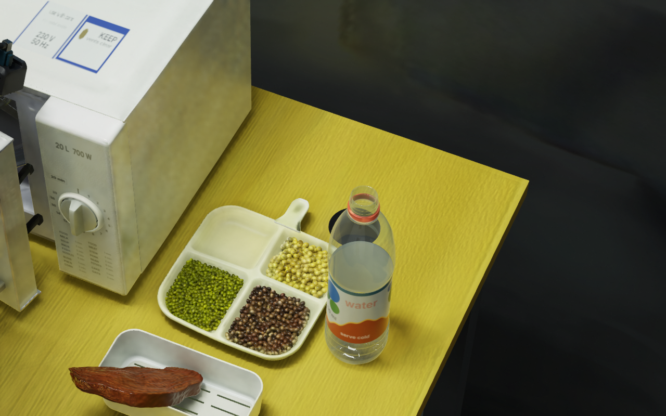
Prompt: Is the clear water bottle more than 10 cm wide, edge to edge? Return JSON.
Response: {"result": false}

